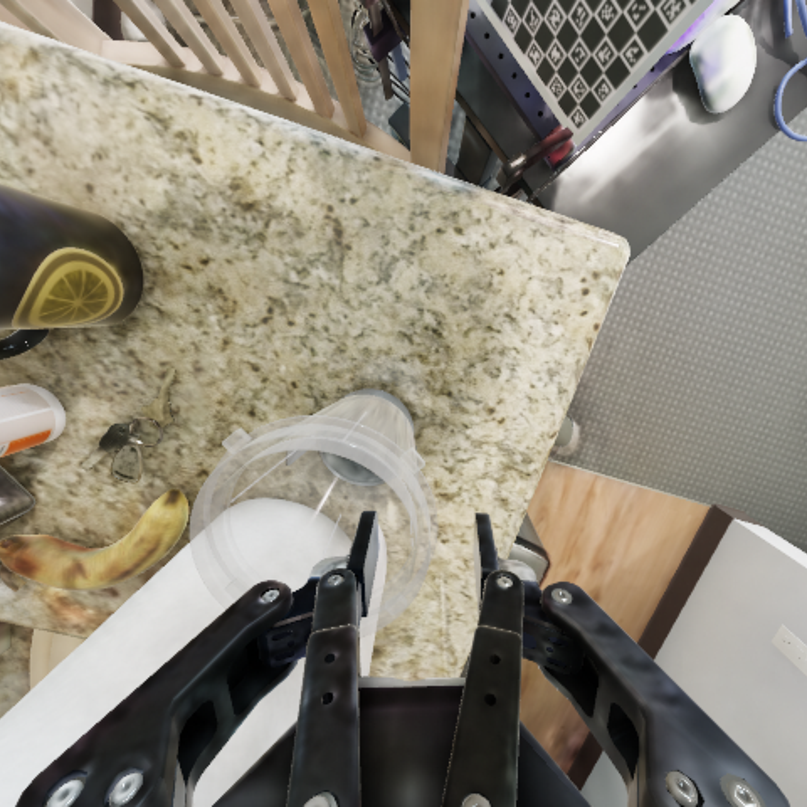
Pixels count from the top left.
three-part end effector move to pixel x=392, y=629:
1 inch to the left, then 8 inches down, then 5 inches forward
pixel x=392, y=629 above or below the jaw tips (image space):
Below
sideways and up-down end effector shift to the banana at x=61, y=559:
12 inches to the left, then 4 inches down
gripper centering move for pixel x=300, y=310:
4 inches to the left, then 4 inches up
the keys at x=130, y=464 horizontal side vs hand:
Left
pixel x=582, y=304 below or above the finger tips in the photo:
Above
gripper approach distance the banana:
4 inches
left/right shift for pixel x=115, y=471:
11 inches to the left
